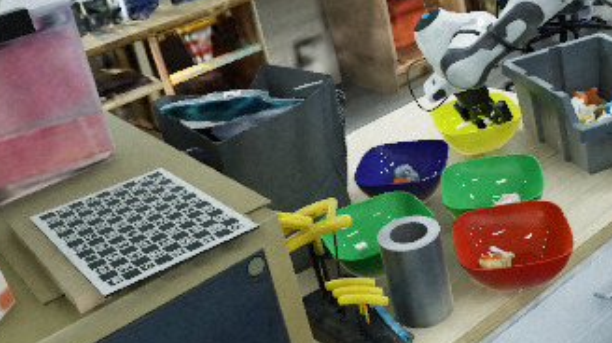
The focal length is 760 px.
Please determine how far apart the grey container seen at x=547, y=71 and the red bowl seen at x=536, y=226 are.
1) 1.19 meters
2) 0.56 meters
2)
What's the depth to the surface at x=36, y=153?
1) 1.23 meters
2) 2.65 meters
1)
How do the grey container seen at x=547, y=71 and the red bowl seen at x=536, y=226 compare, which is closer to the camera?
1) the red bowl
2) the grey container
1)
Range to the chequered board seen at x=159, y=209?
1) 0.61 meters
2) 1.87 meters
3) 1.07 meters
3)
